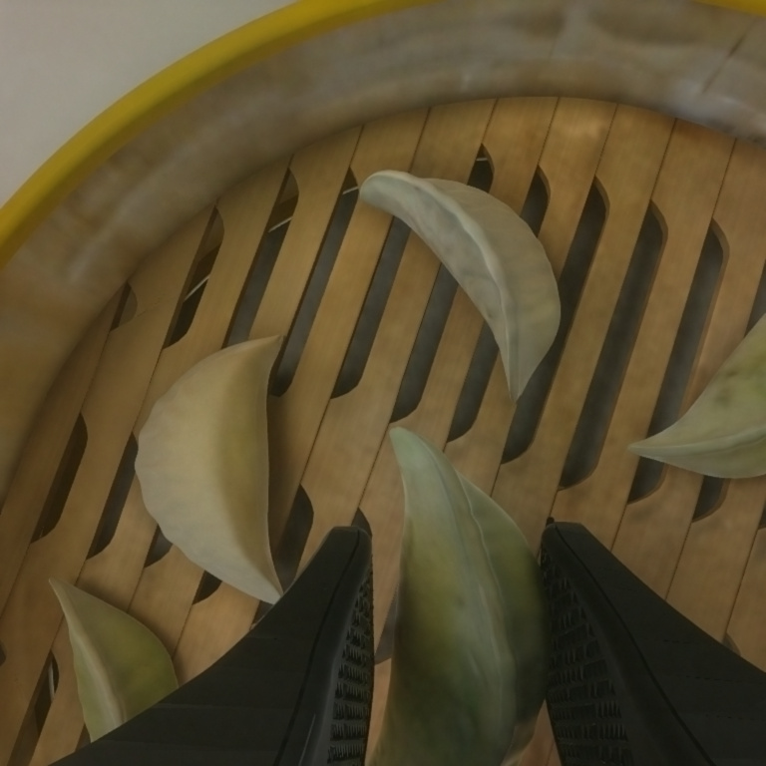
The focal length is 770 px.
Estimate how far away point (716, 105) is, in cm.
16.9
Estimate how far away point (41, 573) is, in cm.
17.4
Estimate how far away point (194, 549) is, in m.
0.16
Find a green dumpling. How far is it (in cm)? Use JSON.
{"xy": [481, 682], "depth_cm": 9.6}
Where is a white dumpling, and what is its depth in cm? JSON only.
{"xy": [463, 225], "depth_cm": 15.0}
